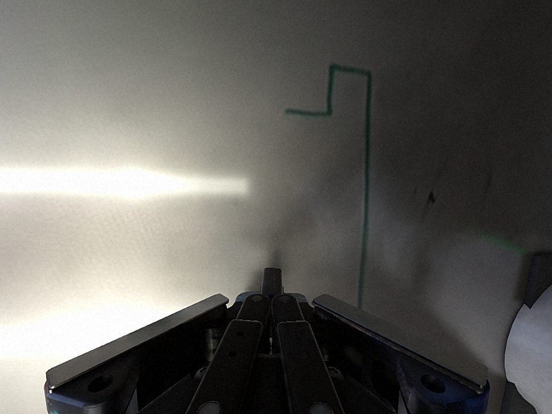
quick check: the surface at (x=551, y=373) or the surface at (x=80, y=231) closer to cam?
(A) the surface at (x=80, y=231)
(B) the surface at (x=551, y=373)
A
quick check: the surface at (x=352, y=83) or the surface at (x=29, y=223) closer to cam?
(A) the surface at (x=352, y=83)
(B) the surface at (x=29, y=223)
B
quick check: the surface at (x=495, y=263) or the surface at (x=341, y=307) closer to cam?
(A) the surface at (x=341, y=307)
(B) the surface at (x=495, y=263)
A
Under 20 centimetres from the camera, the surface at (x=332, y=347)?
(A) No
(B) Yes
B
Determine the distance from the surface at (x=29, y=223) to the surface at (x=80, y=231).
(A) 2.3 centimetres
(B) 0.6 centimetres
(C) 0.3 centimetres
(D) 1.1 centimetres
A
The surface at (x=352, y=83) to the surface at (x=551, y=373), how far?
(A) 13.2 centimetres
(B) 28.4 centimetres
B
